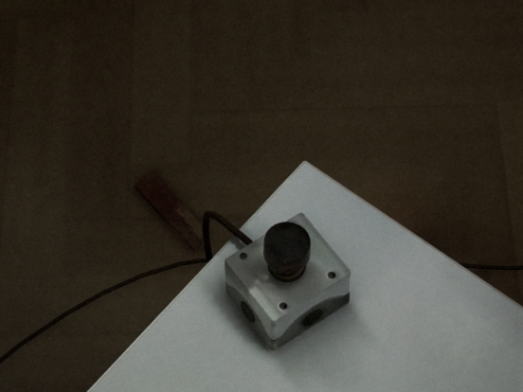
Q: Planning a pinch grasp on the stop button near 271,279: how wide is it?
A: 0.10 m.
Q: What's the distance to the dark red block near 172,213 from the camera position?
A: 2.13 m.
